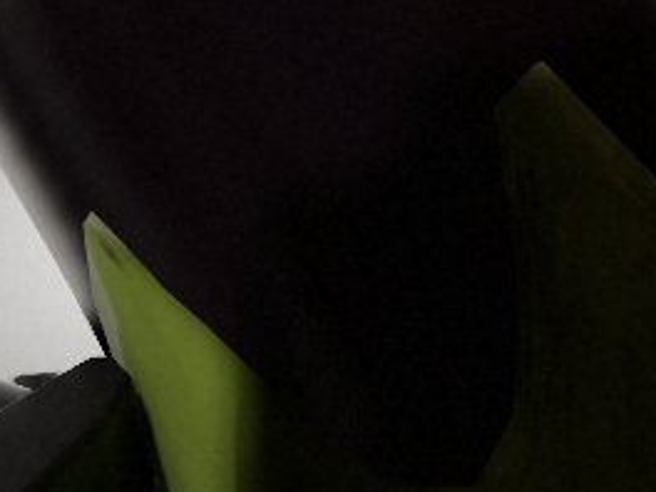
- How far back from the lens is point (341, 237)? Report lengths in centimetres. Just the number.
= 9.0
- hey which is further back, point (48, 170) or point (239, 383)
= point (48, 170)
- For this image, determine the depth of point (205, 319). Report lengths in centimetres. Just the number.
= 9.7
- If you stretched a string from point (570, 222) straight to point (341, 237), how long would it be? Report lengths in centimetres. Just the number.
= 1.4
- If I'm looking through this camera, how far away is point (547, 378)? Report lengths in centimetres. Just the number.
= 8.1
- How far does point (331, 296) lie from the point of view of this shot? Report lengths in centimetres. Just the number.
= 9.0
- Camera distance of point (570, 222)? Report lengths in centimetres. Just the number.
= 8.5
